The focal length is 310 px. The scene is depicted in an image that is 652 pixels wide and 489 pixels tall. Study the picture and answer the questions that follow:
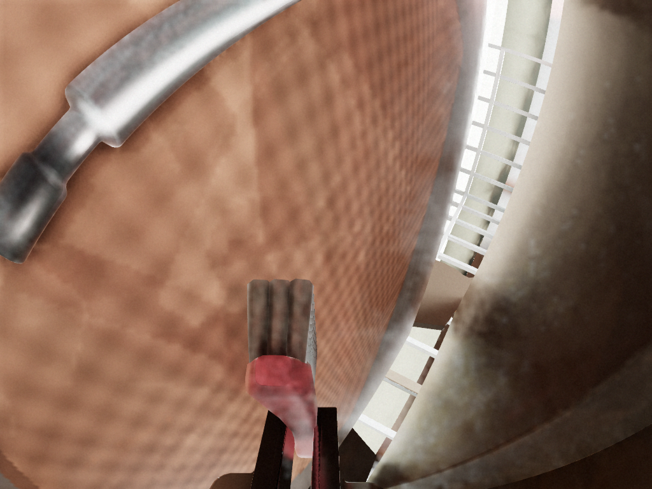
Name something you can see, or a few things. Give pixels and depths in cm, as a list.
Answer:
- red handled brush (293, 379): 3.6 cm
- small silver cylinder (177, 30): 3.1 cm

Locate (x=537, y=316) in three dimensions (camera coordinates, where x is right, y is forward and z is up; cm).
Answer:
(11.8, 14.0, -4.1)

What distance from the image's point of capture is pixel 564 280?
0.394 feet

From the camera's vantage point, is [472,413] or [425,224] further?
[425,224]

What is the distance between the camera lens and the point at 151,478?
7.2 centimetres

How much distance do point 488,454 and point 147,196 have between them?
165 mm

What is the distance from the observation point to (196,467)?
9.5cm

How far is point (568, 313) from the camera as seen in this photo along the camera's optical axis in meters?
0.10

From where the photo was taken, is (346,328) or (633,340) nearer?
(633,340)

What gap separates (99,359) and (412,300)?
1.496 feet

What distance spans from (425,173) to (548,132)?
0.21m

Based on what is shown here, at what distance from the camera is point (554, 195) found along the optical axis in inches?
7.55

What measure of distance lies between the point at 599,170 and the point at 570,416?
4.73 inches

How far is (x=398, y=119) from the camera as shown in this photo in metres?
0.14

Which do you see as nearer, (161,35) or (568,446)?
(161,35)

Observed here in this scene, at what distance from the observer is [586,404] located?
61mm

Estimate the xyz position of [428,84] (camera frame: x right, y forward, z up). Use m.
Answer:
(0.065, 0.167, 0.101)

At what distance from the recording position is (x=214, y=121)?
0.06 m
